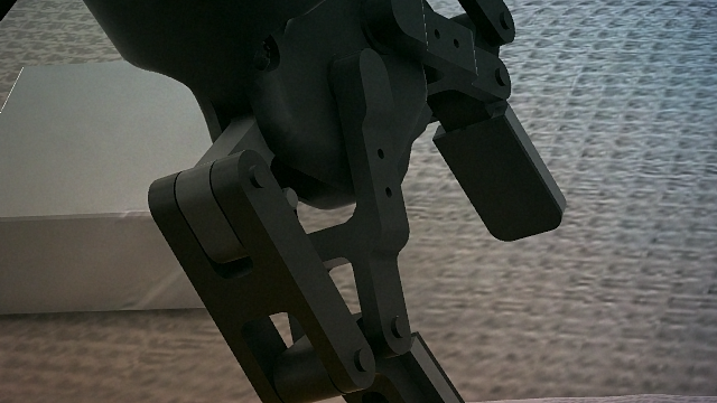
Is pixel (x=346, y=6) set back farther from the camera than pixel (x=306, y=222)? (Y/N)
N
In this picture, how far from the camera is pixel (x=66, y=100)? Reply in plain English.
Pixel (x=66, y=100) is at a depth of 646 millimeters.
Given pixel (x=120, y=349) and pixel (x=337, y=8), return the one closer to the camera. Reply in plain English.
Comparing pixel (x=120, y=349) with pixel (x=337, y=8), the nearer to the camera is pixel (x=337, y=8).
If I drew a straight line from pixel (x=337, y=8) to pixel (x=250, y=72), how long would it be? Reply in plain English.
A string stretched from pixel (x=337, y=8) to pixel (x=250, y=72) would measure 40 millimeters.
How far off is pixel (x=331, y=251) from pixel (x=346, y=6)? Reply in plain English.
The Euclidean distance from pixel (x=346, y=6) to pixel (x=331, y=251) measures 59 millimeters.
